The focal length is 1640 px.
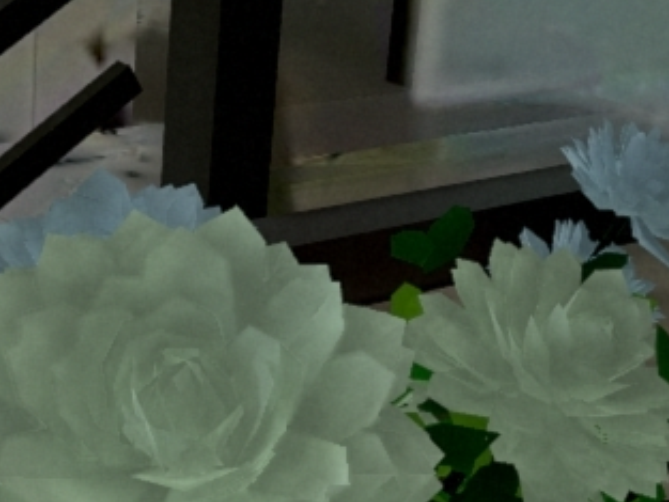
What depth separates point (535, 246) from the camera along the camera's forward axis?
26.9cm

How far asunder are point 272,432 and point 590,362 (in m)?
0.06

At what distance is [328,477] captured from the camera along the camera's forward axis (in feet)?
0.55

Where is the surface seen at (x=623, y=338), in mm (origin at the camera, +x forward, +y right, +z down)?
(219, 39, 12)

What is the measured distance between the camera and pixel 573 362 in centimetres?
20.8

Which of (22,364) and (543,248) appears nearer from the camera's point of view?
(22,364)

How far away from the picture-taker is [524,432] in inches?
8.49

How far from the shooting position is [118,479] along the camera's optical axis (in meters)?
0.17

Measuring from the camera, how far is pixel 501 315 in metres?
0.22

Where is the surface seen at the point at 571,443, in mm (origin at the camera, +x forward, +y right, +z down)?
(211, 31, 25)

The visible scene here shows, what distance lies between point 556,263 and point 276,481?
0.07 m

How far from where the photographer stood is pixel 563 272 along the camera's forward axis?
0.719 feet

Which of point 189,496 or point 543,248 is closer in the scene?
point 189,496

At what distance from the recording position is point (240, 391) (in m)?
0.17

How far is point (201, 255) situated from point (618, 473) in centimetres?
7.1

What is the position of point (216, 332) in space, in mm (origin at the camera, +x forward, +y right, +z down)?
(172, -12, 9)

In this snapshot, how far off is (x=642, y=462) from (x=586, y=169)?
0.194ft

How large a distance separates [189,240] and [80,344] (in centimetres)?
1.6

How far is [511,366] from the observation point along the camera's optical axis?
0.22m
